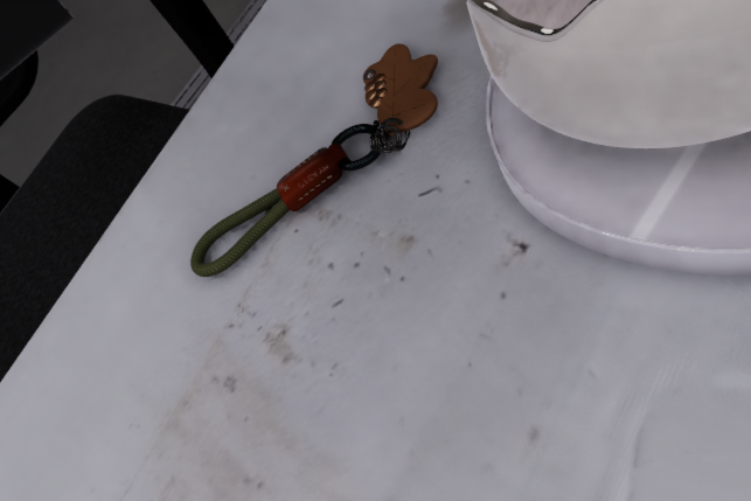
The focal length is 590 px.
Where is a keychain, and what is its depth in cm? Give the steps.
Location: (400, 91)
Edges: (228, 268), (436, 56)
Size in the image = sqrt((436 - 228)**2 + (268 - 56)**2) = 297 px
Real size ~ 15.7 cm
Depth = focal length * real size / size in the image = 590 * 15.7 / 297 = 31.2 cm
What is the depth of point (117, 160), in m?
0.80
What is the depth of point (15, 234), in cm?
84.2
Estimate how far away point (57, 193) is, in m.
0.84
